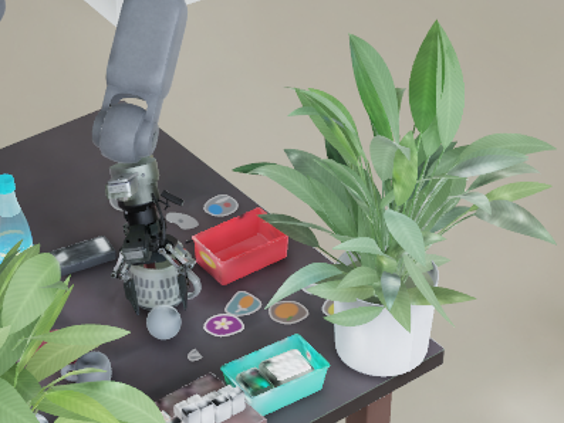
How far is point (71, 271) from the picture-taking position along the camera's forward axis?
274.8 centimetres

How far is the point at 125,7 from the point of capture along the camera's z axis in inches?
98.70

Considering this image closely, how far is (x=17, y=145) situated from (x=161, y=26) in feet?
2.201

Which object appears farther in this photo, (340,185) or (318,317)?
(318,317)

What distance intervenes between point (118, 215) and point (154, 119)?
0.422m

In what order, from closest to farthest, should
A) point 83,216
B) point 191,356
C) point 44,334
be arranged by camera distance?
1. point 44,334
2. point 191,356
3. point 83,216

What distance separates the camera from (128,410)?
6.309 ft

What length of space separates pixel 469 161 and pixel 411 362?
1.169 ft

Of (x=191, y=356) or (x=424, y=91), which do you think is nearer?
(x=424, y=91)

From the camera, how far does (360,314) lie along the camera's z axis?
2426mm

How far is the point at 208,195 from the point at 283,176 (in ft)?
1.775

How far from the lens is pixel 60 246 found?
2811mm

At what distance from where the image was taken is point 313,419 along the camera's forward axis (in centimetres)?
246.9

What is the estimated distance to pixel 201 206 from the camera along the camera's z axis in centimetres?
290.8

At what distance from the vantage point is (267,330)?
103.79 inches

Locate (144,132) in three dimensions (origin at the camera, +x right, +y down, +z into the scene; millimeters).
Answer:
(-213, -122, 2485)

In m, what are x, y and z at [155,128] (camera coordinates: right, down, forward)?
(-0.197, -0.130, 2.506)
